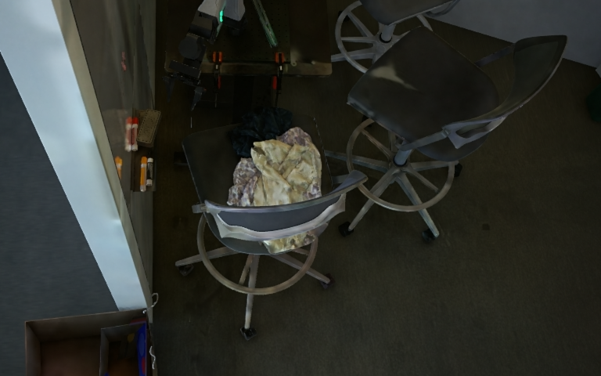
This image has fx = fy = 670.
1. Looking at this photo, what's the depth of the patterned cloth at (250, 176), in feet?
7.6
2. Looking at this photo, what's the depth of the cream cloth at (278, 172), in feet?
7.6
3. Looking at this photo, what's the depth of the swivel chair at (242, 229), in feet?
6.9
